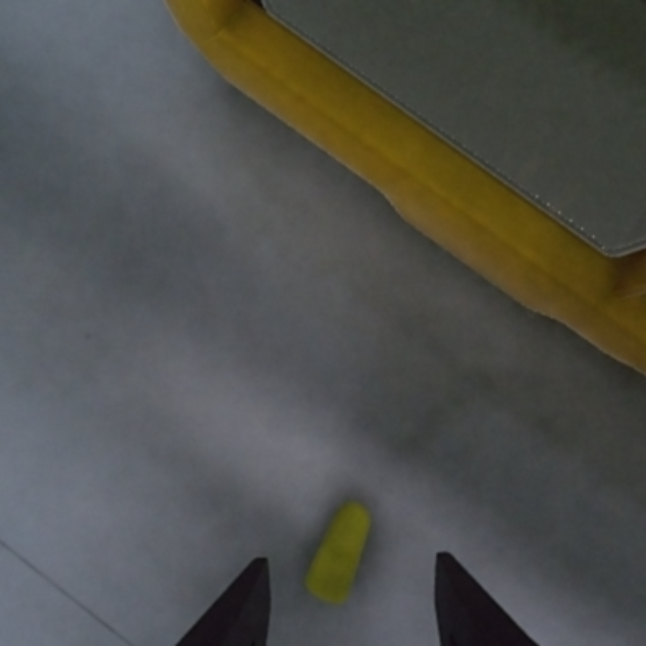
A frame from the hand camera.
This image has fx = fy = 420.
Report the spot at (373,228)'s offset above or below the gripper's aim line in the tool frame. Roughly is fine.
up: 3 inches

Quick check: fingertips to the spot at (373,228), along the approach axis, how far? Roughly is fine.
2 inches

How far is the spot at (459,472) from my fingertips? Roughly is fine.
2 inches

